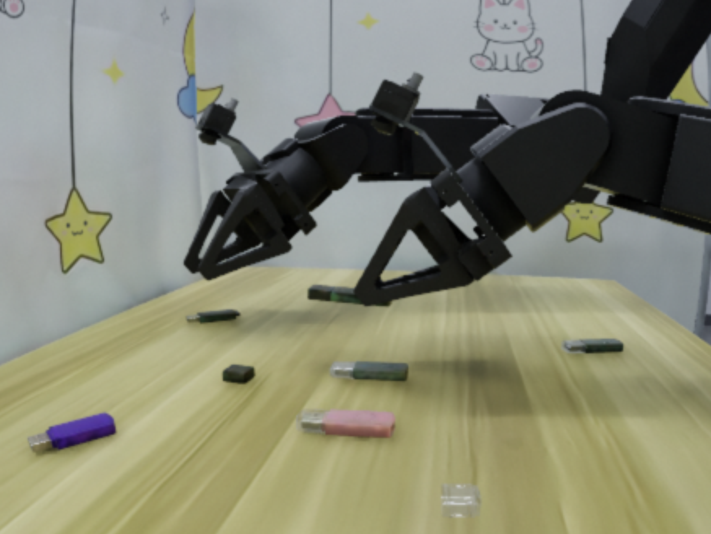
If I'm looking through this camera, how far away is the spot at pixel (155, 342)?
A) 43.4 centimeters
B) 20.2 centimeters
A
Range to the purple usb drive at (59, 442)?
A) 23.7 centimeters
B) 16.7 centimeters
A
Please give distance of the pink usb drive at (386, 422) from the grey usb drive at (379, 375).
A) 8.0 centimeters
B) 11.6 centimeters
C) 5.6 centimeters
A
I need to know if the clear cap at (462, 494) is closer than 10 centimeters to the camera.
A) Yes
B) No
B
In terms of depth, which comes first from the camera: the pink usb drive at (386, 422) or the grey usb drive at (379, 375)?
A) the grey usb drive
B) the pink usb drive
B
